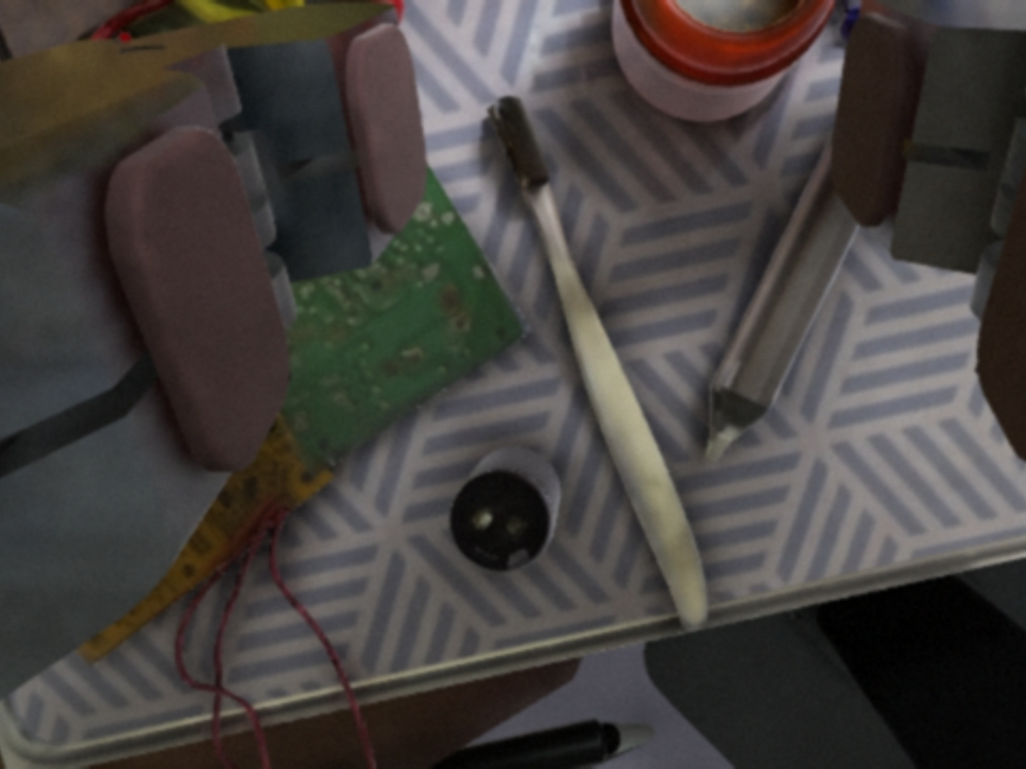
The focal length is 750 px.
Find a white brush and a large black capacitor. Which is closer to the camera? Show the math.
White brush: at (682, 584), depth ≈ 27.1 cm
Large black capacitor: at (494, 511), depth ≈ 24.0 cm
Compare the depths: 24.0 < 27.1
Answer: large black capacitor
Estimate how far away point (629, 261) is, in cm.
27.1
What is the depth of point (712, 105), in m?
0.242
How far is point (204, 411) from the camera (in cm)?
6.4
